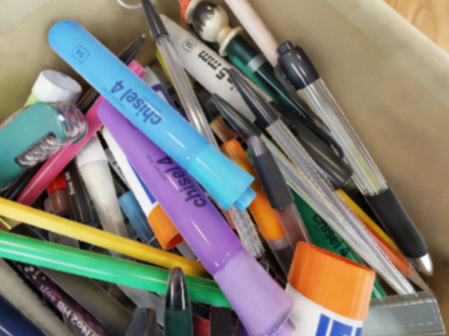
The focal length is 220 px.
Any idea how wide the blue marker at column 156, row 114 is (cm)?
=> 1.7 cm
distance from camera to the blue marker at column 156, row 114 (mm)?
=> 89 mm
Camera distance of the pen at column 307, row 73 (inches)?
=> 3.7 in
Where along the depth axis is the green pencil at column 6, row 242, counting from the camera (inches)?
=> 3.5 in
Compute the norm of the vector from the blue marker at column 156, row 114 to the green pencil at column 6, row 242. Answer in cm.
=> 8.0 cm
